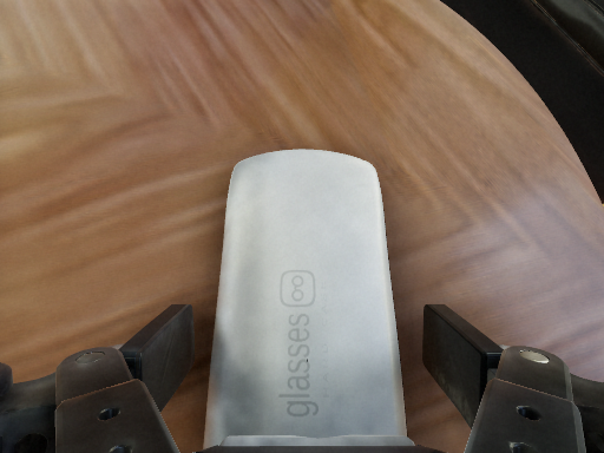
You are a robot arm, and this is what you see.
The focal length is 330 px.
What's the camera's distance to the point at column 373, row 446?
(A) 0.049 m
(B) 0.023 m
(A) 0.049 m
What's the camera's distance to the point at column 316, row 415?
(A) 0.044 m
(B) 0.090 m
(B) 0.090 m
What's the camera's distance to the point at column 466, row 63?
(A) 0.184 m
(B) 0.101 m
(A) 0.184 m
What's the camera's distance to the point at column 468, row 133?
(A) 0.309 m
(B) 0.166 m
(B) 0.166 m
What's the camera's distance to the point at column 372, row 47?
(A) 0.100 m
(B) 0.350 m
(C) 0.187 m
(C) 0.187 m
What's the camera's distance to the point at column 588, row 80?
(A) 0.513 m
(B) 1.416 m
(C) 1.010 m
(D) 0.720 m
(C) 1.010 m
